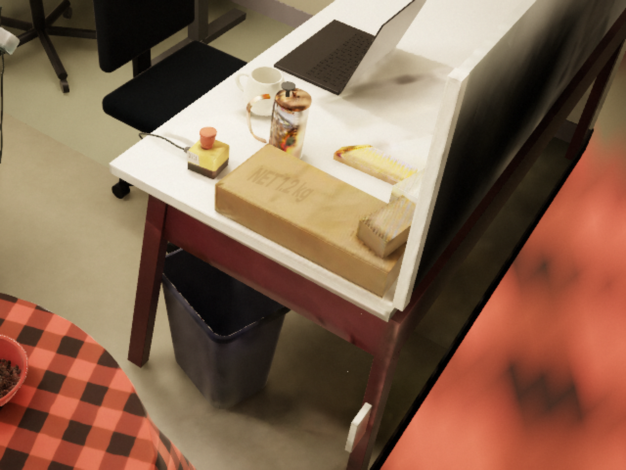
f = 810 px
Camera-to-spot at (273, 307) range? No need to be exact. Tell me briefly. It's roughly 2.2 m from the lens.
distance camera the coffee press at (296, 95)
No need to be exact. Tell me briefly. Roughly 1.9 m.
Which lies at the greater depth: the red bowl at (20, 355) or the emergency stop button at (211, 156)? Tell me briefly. The emergency stop button is deeper.
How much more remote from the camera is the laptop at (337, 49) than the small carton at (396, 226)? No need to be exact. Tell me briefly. Around 0.7 m deeper.
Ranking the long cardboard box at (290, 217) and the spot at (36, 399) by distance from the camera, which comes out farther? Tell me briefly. Probably the long cardboard box at (290, 217).
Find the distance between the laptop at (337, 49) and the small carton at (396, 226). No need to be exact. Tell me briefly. About 0.9 m apart.
